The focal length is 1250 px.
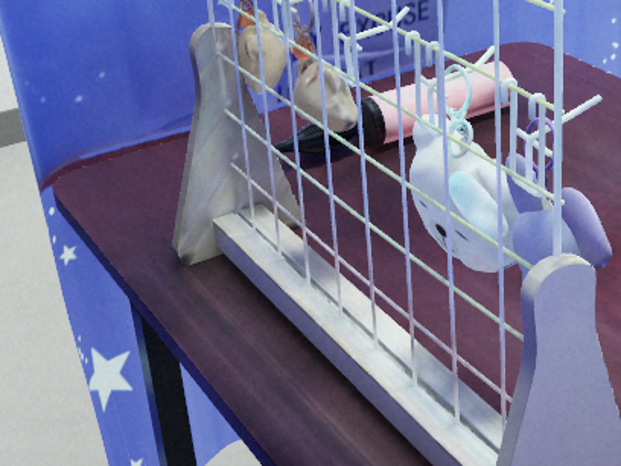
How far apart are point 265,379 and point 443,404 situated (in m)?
0.149

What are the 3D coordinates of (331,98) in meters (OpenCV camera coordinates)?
(0.014, -0.094, 0.867)

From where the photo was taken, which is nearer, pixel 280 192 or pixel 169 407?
pixel 280 192

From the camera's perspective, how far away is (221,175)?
104.1 cm

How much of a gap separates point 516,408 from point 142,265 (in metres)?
0.484

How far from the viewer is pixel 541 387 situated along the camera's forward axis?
0.651 m

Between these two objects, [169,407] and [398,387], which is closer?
[398,387]

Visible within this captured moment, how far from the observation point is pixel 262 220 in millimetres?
1044

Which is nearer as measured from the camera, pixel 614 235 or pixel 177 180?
pixel 614 235

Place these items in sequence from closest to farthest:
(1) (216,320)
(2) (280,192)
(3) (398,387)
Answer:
1. (3) (398,387)
2. (1) (216,320)
3. (2) (280,192)

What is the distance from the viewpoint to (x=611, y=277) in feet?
3.208

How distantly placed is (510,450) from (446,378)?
6.61 inches

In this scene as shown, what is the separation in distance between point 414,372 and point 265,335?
168mm

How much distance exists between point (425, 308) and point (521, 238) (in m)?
0.305

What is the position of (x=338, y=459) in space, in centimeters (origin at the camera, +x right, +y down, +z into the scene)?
(1.8, 14.7, 81.5)

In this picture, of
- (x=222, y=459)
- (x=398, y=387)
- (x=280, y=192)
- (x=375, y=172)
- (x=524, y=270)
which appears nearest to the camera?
(x=524, y=270)

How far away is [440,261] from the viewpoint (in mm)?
1026

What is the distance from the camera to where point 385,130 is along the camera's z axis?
1.208 meters

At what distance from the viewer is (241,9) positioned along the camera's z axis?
92.5 cm

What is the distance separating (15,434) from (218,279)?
47.34 inches

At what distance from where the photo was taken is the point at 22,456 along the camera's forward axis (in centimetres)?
206.9

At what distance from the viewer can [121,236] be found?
111.6 cm

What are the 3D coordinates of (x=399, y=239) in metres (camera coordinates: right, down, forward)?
(0.076, 0.006, 1.064)
